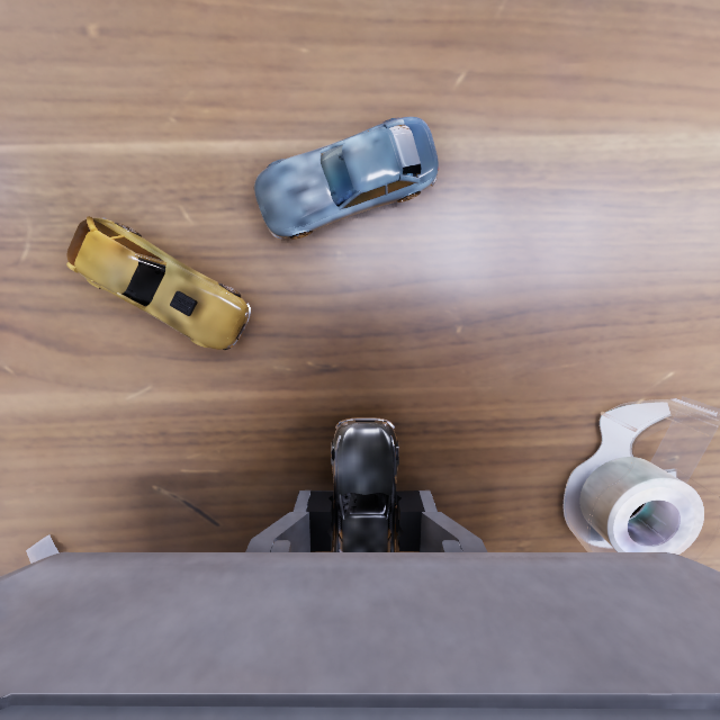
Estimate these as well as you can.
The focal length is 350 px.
[request] Guess how far the yellow toy car seen at <189, 291> is from the lens. (in inches) No need to be exact. Leave out the unit.
[reply] 6
[request] Depth to the dark silver toy car seen at <375, 501>, please. (in inches) No need to be exact. Leave out the unit.
[reply] 6
[request] how far the spot at <201, 678> from the spot at <241, 30>
(in inches) No need to be exact. Leave out the unit.
[reply] 8
